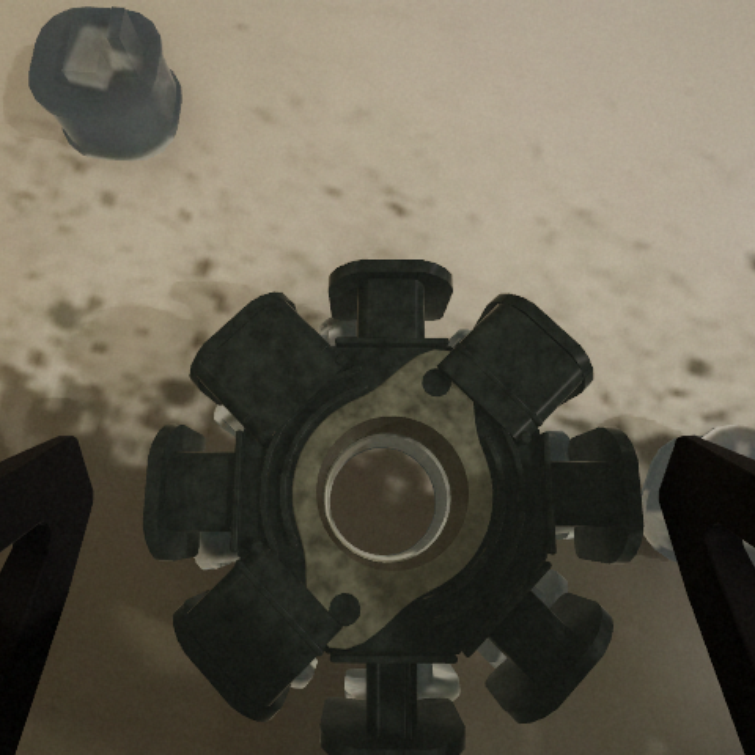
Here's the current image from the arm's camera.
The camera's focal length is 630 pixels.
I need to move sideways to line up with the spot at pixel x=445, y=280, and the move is 0.012 m to the right.
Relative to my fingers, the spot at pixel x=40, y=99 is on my left.
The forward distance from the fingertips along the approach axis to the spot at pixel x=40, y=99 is 0.081 m.
